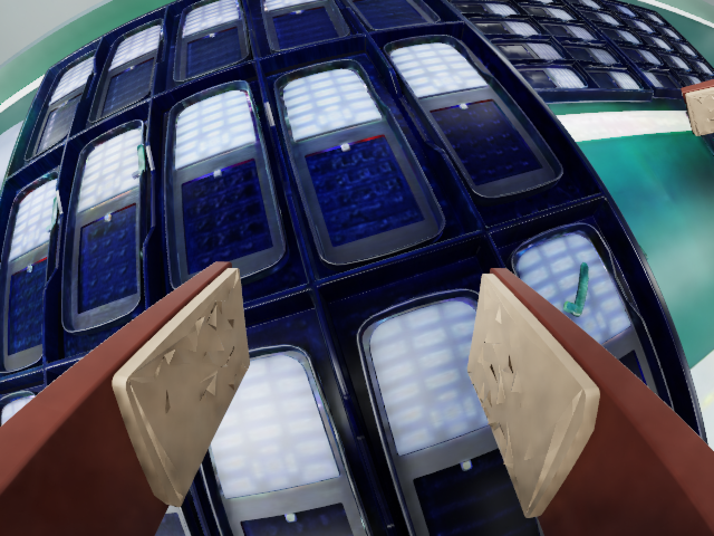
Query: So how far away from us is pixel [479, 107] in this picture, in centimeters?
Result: Around 16.8cm
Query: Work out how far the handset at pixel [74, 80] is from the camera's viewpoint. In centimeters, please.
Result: Around 20.5cm
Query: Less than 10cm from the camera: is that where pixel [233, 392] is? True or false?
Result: True
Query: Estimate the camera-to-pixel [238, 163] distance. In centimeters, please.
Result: Around 15.9cm
